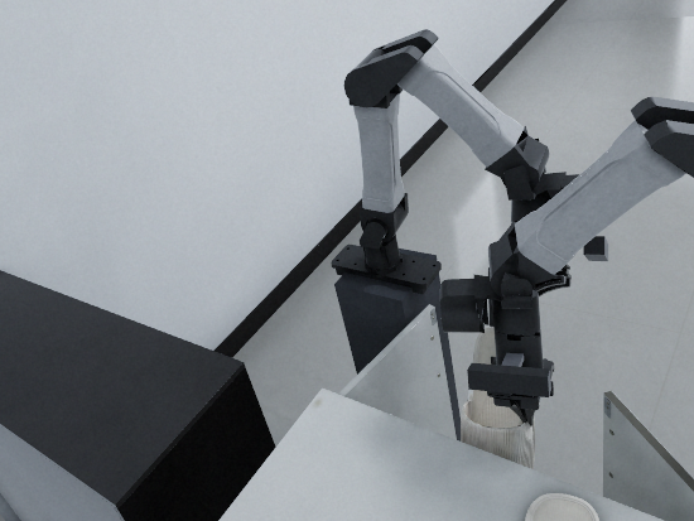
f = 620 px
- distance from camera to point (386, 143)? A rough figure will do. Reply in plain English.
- Relative to the camera, point (386, 143) sits at a depth of 3ft.
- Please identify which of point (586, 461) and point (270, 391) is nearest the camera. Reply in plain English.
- Checking point (586, 461) against point (270, 391), the one with less depth is point (586, 461).
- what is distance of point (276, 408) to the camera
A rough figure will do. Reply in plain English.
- The image puts point (276, 408) at a depth of 7ft.
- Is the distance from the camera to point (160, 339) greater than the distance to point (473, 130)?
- Yes.
